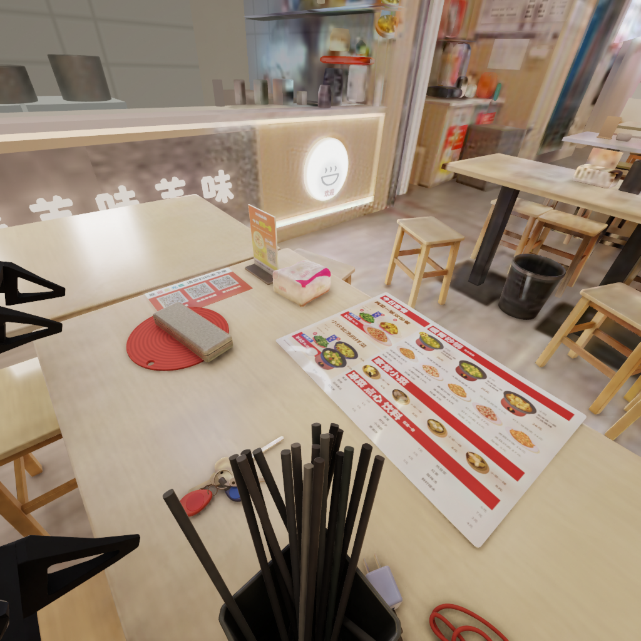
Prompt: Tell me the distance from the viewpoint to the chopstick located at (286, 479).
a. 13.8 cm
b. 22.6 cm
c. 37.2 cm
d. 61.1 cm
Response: b

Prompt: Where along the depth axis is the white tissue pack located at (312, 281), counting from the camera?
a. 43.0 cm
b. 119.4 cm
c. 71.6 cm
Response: c

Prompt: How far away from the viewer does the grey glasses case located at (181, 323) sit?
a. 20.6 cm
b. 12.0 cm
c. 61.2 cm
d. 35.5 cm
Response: c

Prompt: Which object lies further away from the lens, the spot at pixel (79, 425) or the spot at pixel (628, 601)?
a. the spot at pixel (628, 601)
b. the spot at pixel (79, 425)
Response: b

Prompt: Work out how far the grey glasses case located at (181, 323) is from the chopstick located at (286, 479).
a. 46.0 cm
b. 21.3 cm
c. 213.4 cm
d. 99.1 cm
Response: a

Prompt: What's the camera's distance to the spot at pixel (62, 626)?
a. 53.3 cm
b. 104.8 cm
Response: a

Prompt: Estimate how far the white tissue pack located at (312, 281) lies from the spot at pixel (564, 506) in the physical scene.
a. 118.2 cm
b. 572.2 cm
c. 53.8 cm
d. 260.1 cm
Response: c

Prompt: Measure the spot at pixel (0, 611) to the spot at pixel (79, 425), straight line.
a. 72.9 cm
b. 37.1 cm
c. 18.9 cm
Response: b

